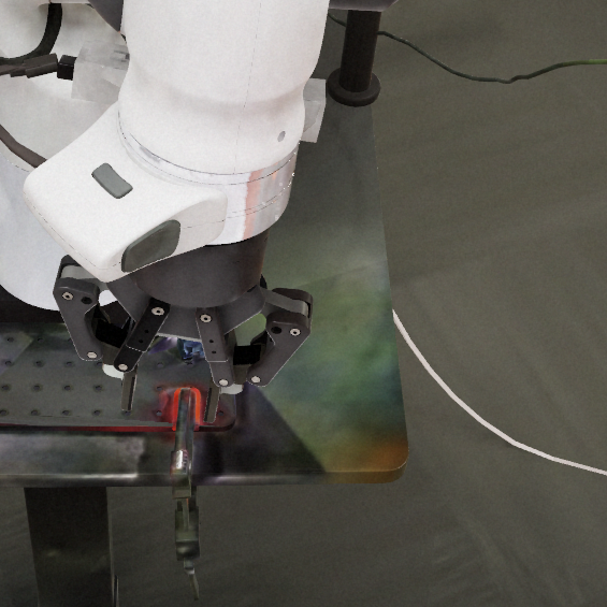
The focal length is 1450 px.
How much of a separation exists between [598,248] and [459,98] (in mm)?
412

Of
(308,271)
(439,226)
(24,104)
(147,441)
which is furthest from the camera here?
(439,226)

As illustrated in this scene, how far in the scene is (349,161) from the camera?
1429 mm

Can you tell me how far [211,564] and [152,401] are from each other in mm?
808

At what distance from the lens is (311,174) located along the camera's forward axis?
141.3 centimetres

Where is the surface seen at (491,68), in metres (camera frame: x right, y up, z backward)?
(0.349, 0.437, -2.695)

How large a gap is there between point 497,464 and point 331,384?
922 millimetres

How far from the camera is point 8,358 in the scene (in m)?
1.232

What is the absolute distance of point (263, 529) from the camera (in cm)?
201.7

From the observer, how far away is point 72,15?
3.526 feet

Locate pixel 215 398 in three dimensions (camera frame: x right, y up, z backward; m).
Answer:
(-0.050, -0.054, -0.826)

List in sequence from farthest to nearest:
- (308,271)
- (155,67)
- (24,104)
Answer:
(308,271) > (24,104) > (155,67)

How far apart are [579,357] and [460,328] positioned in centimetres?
19.1

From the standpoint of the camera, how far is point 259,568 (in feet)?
6.483

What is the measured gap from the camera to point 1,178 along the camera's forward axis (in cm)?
115.2

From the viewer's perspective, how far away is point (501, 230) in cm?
242.6

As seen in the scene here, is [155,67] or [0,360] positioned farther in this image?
[0,360]

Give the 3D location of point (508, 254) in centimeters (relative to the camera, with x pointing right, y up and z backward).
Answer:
(33.9, 8.2, -239.3)

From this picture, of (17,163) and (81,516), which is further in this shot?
(81,516)

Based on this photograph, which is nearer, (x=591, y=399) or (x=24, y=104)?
(x=24, y=104)

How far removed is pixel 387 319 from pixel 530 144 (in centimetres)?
134.2

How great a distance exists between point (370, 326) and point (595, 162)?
1363mm

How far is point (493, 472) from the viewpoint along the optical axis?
2.109 meters
